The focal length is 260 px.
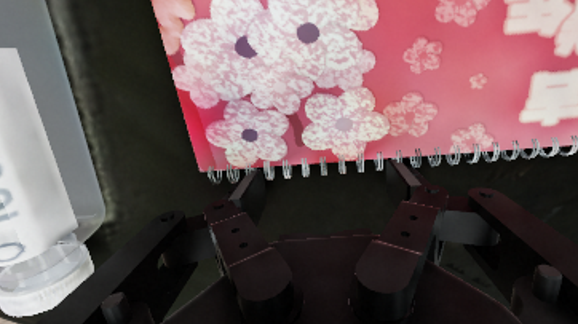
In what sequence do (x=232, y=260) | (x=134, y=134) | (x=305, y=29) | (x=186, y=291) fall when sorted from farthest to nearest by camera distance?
(x=186, y=291) → (x=134, y=134) → (x=305, y=29) → (x=232, y=260)

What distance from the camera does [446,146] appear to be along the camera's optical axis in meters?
0.129

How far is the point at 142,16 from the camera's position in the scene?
0.426ft

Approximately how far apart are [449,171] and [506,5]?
0.288ft

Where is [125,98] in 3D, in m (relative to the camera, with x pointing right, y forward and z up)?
(-0.085, 0.149, 0.035)

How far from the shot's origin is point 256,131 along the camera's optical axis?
0.138 m

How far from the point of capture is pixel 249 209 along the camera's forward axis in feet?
0.418

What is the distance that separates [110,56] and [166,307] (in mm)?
121

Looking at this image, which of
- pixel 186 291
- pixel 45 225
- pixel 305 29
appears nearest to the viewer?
pixel 305 29

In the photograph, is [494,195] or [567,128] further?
[567,128]

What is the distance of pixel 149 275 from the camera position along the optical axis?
0.295 ft

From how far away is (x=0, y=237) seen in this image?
0.413 ft

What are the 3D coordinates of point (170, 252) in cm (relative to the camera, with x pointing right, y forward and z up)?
(-4.4, 10.9, -3.5)

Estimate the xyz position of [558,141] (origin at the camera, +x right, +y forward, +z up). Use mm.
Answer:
(143, 118, 11)

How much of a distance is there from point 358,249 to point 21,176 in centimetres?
14.1

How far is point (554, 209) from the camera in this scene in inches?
5.76

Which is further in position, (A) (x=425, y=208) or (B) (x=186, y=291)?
(B) (x=186, y=291)

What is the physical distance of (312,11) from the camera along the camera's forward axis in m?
0.111

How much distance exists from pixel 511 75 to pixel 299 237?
126 mm

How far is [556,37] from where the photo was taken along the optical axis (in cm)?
10.1

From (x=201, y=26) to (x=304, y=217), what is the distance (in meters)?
0.120

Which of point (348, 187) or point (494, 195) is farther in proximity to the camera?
point (348, 187)
